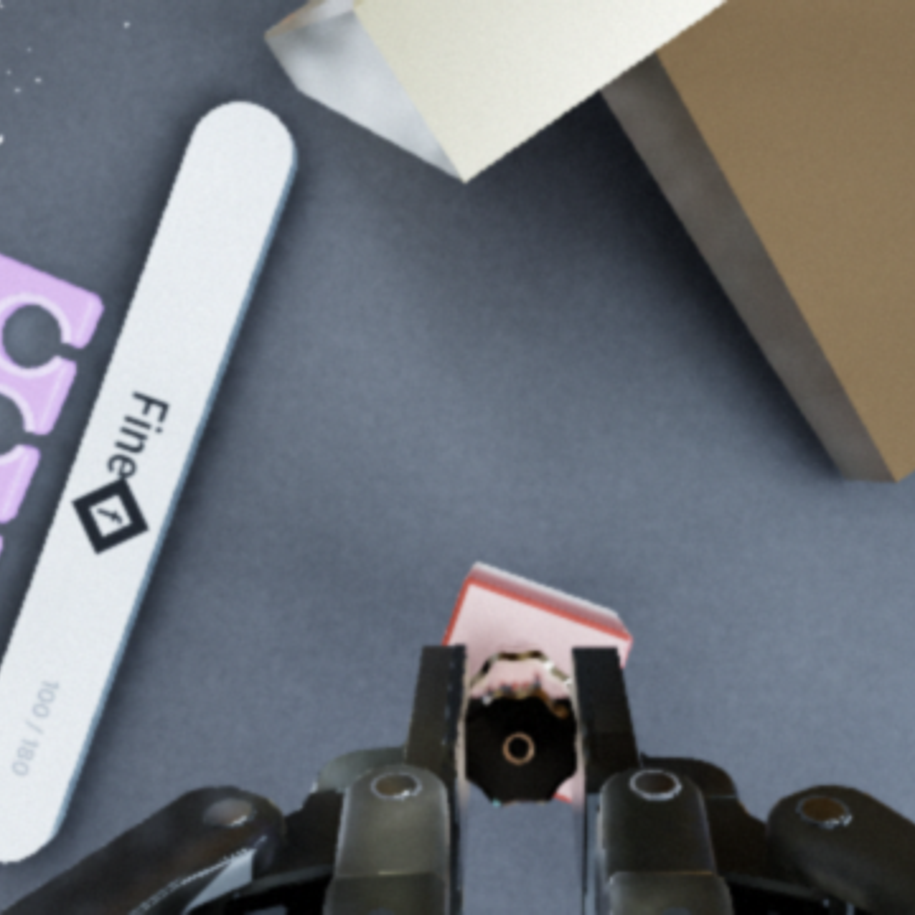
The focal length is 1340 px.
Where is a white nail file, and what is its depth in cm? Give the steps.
Position in the image: (169, 359)
Opposite edges: (73, 464), (177, 502)
Size in the image = √((177 - 73)² + (502 - 464)²) = 111 px
True size ≈ 2.4 cm
Depth = focal length · true size / size in the image = 1340 · 2.4 / 111 = 29.0 cm
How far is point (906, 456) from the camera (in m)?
0.258
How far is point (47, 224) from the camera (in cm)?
30.2
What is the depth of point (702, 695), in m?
0.299
